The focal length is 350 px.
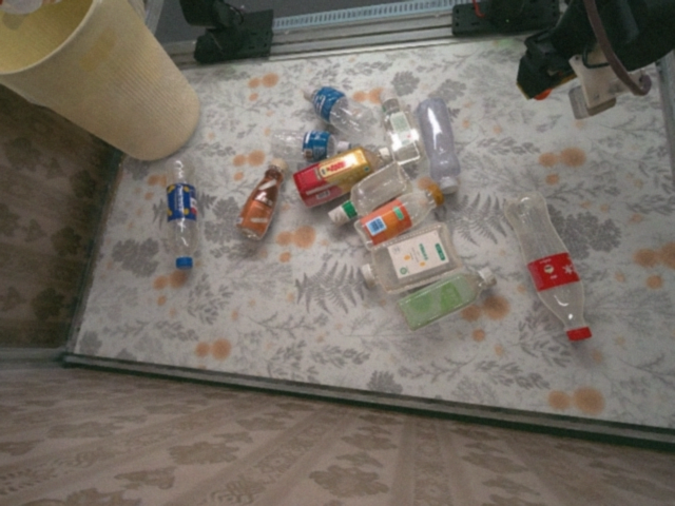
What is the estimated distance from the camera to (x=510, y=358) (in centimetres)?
55.9

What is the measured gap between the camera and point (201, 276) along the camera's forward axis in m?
0.718

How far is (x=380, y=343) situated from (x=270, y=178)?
37.7 cm

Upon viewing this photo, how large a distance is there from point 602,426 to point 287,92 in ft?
2.785

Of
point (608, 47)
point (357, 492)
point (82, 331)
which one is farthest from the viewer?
point (82, 331)

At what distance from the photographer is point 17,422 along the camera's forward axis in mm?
372

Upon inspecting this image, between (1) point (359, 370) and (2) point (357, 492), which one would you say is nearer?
(2) point (357, 492)

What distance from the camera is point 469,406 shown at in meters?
0.576

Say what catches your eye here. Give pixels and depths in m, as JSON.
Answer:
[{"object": "clear bluish plastic bottle", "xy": [434, 129], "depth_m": 0.629}, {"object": "cream bin", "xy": [154, 116], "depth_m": 0.716}, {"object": "brown plastic bottle", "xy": [264, 194], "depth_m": 0.677}]

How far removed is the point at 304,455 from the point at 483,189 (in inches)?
20.63

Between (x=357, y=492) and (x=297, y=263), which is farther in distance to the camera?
(x=297, y=263)

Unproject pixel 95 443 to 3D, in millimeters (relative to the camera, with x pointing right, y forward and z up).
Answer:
(-228, 332, -180)

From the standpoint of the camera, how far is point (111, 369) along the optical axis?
1.582 meters

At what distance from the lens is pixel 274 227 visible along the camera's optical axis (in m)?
0.712

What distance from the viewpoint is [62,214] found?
783 millimetres

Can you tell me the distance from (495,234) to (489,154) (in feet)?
0.515

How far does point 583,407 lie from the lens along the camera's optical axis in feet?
1.711

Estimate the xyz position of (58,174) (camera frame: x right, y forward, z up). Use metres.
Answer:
(-0.611, 0.771, 0.172)
